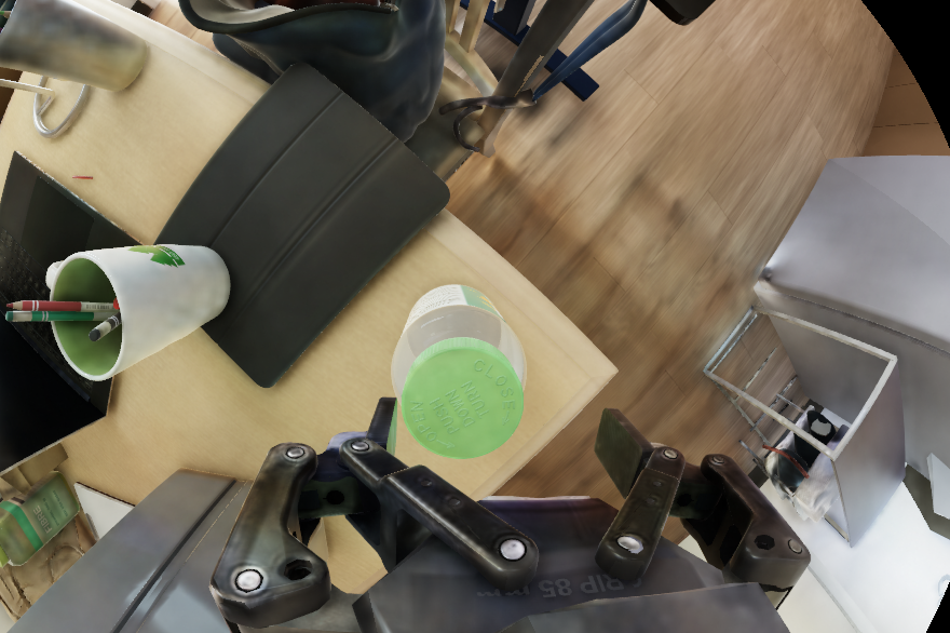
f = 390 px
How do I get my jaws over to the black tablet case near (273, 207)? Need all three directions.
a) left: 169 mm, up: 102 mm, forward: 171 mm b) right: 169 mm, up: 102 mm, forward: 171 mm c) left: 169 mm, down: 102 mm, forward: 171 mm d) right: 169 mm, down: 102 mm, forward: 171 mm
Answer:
a
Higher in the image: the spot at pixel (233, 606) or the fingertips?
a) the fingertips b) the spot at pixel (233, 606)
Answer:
a
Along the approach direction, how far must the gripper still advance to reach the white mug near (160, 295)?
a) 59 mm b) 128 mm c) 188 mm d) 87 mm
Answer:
a
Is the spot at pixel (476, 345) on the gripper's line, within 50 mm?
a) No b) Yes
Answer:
b
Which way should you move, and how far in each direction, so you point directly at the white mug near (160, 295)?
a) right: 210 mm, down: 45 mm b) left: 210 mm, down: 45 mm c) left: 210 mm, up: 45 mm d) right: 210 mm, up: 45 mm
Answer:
c
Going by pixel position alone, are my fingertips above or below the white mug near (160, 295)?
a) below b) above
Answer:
a
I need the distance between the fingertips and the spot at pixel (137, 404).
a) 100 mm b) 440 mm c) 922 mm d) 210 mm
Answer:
b
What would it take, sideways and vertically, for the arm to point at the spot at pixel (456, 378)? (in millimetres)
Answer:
left: 19 mm, up: 8 mm
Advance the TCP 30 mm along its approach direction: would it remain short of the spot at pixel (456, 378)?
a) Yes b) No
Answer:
b
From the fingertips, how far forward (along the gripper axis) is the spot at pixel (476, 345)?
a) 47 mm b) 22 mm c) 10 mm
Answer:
b
